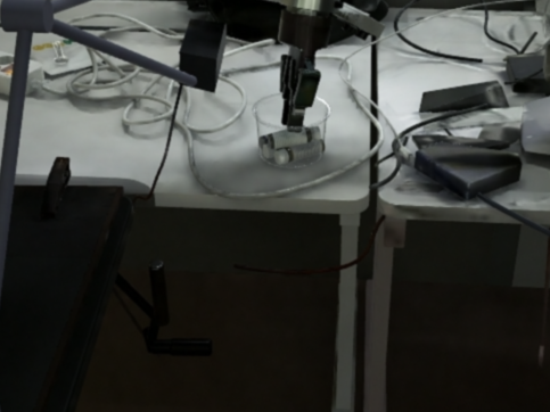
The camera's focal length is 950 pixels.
**Question:** Camera distance of the container located at (292,145)? Tell me briefly.
**Answer:** Its depth is about 1.41 m.

**Question:** The power brick located at (486,175) length? Tell me briefly.
**Answer:** Roughly 0.15 m at its longest.

**Question:** What's the depth to the power brick located at (486,175)? Tell me briefly.
**Answer:** 1.36 m from the camera.

**Question:** Work out how far the white power cable located at (187,129) is from the camera's viewpoint. Tell me briefly.
**Answer:** It's 1.51 m away.

**Question:** Report the point-to-point distance between the white power cable located at (187,129) and the container located at (292,145). Tell me briefly.
**Answer:** Somewhere around 0.20 m.

